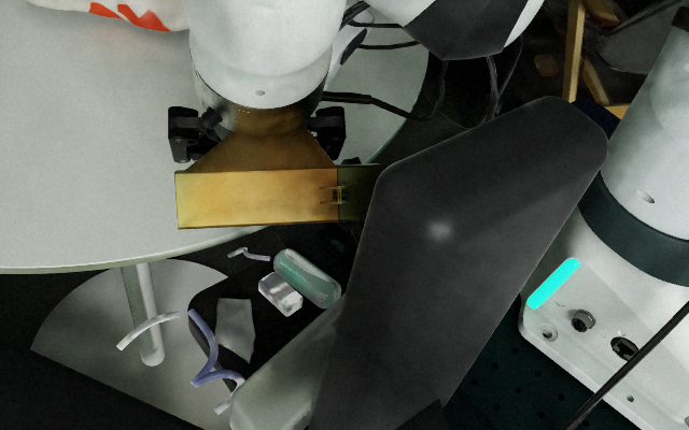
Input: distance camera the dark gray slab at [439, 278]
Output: 25.6 centimetres
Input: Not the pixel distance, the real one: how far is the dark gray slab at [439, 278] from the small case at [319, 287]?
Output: 28.7 centimetres
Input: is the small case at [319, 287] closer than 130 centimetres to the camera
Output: yes
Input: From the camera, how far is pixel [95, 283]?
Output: 176.1 centimetres
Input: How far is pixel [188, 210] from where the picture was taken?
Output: 40.6 centimetres
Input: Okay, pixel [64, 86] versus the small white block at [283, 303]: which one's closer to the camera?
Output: the small white block at [283, 303]
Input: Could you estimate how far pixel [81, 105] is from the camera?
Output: 69.1 centimetres
